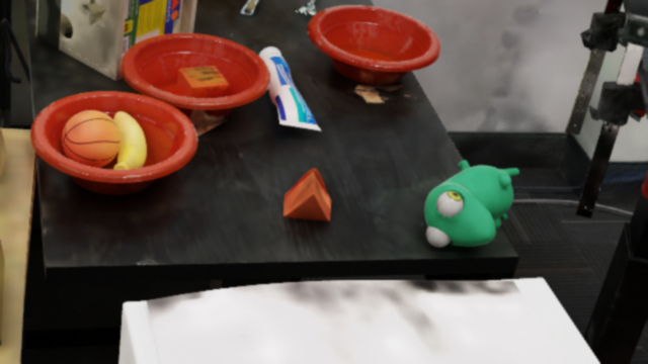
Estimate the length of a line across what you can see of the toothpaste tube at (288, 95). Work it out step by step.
Actual size ≈ 3.4 cm
Edges: (274, 104), (298, 91)
Size in pixels = √((298 - 274)² + (104 - 91)²) = 27 px
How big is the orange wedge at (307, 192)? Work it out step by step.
Actual size ≈ 5.1 cm
Edges: (307, 171), (307, 219)
Size in pixels = 219 - 171 = 48 px
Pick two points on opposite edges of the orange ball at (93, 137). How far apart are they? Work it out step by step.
Actual size ≈ 6.2 cm
Edges: (63, 130), (120, 145)
Size in pixels = √((120 - 63)² + (145 - 130)²) = 59 px
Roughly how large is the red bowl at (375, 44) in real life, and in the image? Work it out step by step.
Actual size ≈ 17.0 cm
Edges: (307, 34), (438, 56)
Size in pixels = √((438 - 307)² + (56 - 34)²) = 133 px
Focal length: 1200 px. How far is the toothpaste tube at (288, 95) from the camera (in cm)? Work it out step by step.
Depth = focal length × actual size / size in pixels = 1200 × 3.4 / 27 = 151.1 cm
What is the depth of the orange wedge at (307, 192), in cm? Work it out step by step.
Depth = focal length × actual size / size in pixels = 1200 × 5.1 / 48 = 127.5 cm
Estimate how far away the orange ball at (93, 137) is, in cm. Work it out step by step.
Depth = focal length × actual size / size in pixels = 1200 × 6.2 / 59 = 126.1 cm
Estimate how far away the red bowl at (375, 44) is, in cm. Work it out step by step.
Depth = focal length × actual size / size in pixels = 1200 × 17.0 / 133 = 153.4 cm
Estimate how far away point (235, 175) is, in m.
1.338
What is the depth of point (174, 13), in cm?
153.0
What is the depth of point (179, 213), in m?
1.261
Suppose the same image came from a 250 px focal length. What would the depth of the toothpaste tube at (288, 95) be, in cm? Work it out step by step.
Depth = focal length × actual size / size in pixels = 250 × 3.4 / 27 = 31.5 cm
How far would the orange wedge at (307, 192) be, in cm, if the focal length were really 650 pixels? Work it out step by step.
Depth = focal length × actual size / size in pixels = 650 × 5.1 / 48 = 69.1 cm
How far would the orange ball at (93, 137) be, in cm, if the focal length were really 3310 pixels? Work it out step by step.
Depth = focal length × actual size / size in pixels = 3310 × 6.2 / 59 = 347.8 cm
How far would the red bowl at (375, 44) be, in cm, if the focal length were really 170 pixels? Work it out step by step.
Depth = focal length × actual size / size in pixels = 170 × 17.0 / 133 = 21.7 cm
